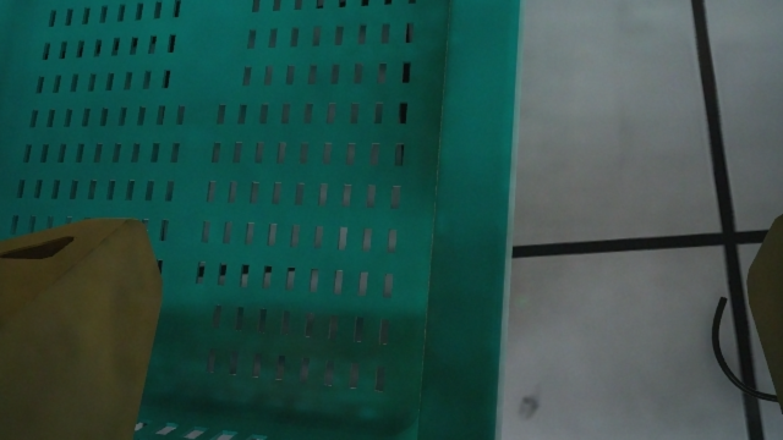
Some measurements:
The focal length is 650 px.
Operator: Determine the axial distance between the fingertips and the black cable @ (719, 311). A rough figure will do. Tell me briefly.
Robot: Around 6 centimetres to go.
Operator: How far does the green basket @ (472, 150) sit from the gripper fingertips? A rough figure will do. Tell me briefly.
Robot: Around 3 centimetres, I'd say.
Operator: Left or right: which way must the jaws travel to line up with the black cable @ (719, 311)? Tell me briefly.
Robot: Easy: right.
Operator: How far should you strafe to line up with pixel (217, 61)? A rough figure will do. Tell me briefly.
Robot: Something like 8 centimetres to the left.
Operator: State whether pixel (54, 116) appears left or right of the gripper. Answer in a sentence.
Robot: I'd say left.
